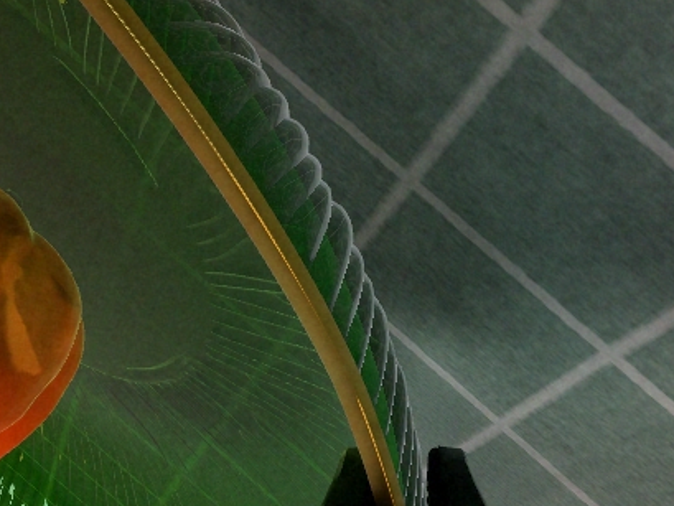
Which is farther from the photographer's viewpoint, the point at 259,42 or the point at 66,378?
the point at 66,378

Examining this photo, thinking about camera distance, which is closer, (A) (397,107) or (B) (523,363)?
(A) (397,107)

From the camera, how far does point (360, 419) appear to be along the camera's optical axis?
10.1cm

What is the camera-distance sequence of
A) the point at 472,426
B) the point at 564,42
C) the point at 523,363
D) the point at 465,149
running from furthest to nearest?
the point at 472,426
the point at 523,363
the point at 465,149
the point at 564,42

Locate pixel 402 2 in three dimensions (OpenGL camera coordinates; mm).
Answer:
(10, 38, -129)

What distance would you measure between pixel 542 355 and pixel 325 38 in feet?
0.229

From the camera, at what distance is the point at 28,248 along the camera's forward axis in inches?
7.16

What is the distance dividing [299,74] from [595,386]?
78mm

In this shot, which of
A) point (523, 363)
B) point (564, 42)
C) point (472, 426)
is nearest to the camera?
point (564, 42)

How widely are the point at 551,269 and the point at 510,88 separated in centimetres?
3.4

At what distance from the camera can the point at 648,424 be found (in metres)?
0.154

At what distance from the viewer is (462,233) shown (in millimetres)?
152

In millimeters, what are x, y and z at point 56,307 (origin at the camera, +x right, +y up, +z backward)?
(-58, -11, -183)

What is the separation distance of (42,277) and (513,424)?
0.102m

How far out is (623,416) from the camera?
6.15 inches

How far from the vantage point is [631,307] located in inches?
5.49

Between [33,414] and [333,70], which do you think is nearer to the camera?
[333,70]

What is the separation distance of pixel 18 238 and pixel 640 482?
5.25 inches

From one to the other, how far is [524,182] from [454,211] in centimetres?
1.7

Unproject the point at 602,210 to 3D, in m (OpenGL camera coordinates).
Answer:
(0.041, 0.007, -0.131)

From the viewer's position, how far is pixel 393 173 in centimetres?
15.3

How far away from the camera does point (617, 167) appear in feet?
0.409

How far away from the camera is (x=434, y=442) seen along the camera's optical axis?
20.1cm
